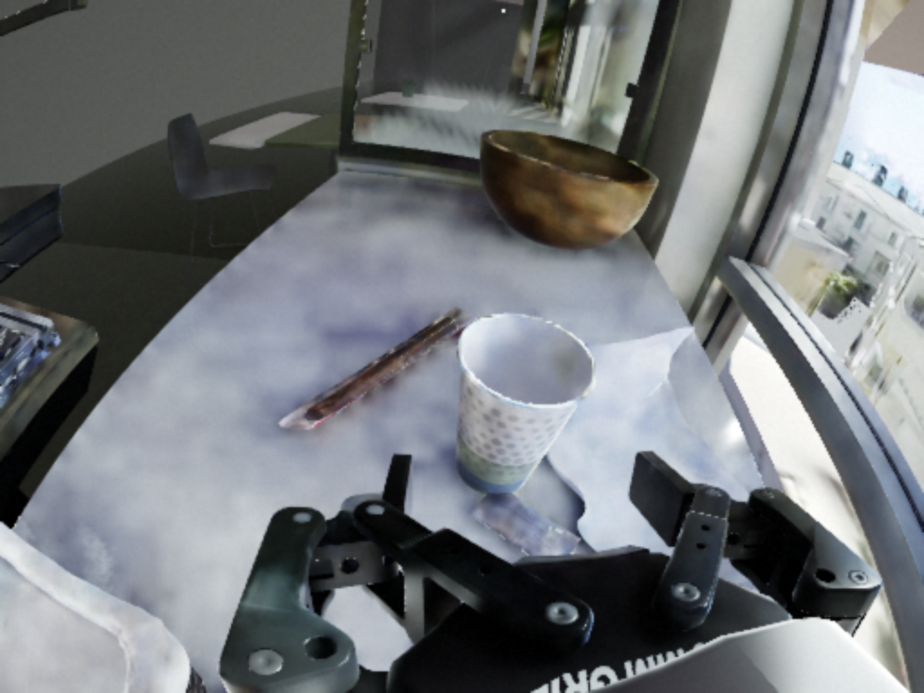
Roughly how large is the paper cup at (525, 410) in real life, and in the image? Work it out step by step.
Real span: about 12.1 cm
Endpoints: (525, 483), (527, 316)
Span in the image = sqrt((527 - 525)^2 + (483 - 316)^2) = 167 px
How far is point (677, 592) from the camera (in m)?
0.06
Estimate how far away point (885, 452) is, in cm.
30.2
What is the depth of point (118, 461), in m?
0.26
